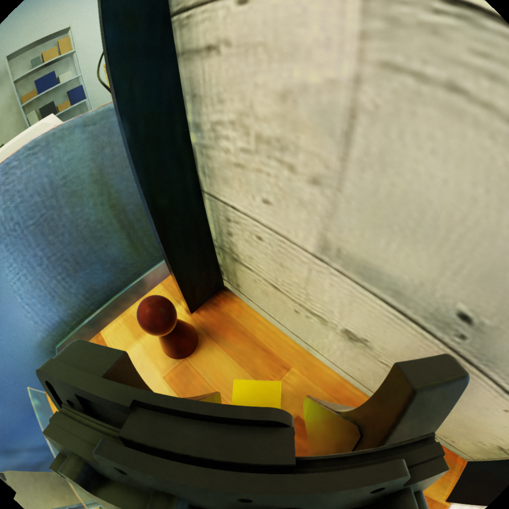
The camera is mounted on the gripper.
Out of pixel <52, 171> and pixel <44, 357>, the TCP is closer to pixel <52, 171>.
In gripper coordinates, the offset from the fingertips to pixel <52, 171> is 20.8 cm to the left, 16.5 cm up and 5.8 cm forward.
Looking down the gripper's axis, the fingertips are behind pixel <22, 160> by 3.0 cm.
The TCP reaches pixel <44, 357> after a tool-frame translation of 30.7 cm to the left, 6.9 cm down and 4.3 cm forward.
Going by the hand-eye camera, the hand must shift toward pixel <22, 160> up.
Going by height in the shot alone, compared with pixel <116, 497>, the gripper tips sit higher.
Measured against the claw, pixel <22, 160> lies left.
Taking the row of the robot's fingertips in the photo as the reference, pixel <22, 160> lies above it.
